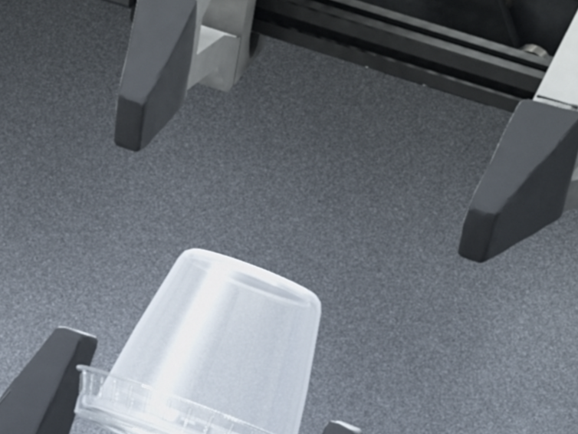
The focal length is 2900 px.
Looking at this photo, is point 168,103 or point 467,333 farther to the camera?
point 467,333

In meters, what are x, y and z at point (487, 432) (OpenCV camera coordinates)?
(0.055, 0.060, 0.810)

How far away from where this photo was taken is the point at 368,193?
33.58 inches

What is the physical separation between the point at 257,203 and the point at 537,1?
0.231 metres

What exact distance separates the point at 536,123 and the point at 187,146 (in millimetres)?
324

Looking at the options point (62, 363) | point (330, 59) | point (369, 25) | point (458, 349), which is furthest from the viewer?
point (330, 59)

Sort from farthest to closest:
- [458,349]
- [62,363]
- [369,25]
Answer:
[458,349] > [369,25] > [62,363]

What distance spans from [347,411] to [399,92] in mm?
110

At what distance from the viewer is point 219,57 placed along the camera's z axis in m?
0.607

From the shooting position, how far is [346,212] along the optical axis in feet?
2.787

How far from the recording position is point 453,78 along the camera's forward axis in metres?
0.620

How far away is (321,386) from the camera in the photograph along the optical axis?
0.819m

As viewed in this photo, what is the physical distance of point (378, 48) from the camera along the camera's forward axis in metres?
0.626

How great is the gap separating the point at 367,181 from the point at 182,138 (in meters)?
0.057

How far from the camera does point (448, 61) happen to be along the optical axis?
61.8cm

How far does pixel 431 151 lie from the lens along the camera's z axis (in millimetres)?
861

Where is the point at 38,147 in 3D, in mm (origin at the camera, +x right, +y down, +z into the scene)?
(-75, -21, 864)

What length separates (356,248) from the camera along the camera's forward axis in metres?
0.843

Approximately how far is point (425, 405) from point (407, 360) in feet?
0.050

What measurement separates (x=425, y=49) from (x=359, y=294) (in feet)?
0.735

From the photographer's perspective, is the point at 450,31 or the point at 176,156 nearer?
the point at 450,31

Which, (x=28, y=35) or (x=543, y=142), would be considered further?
(x=28, y=35)

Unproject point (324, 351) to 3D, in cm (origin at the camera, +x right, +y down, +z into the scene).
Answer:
(1.0, 3.8, 82.5)
